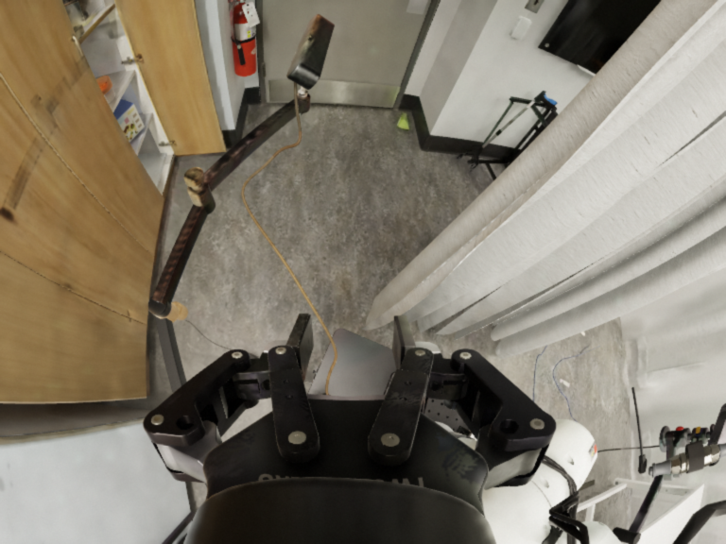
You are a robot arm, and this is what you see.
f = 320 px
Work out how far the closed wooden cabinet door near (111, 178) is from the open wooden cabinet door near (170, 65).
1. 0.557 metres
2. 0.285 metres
1. 0.557 metres
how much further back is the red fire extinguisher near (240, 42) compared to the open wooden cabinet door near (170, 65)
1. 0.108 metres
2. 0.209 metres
2. 0.209 metres
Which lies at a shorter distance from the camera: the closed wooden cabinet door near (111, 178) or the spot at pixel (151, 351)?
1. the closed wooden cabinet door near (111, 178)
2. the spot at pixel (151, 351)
1. the closed wooden cabinet door near (111, 178)
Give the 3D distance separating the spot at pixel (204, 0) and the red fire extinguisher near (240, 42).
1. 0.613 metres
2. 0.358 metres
2. 0.358 metres
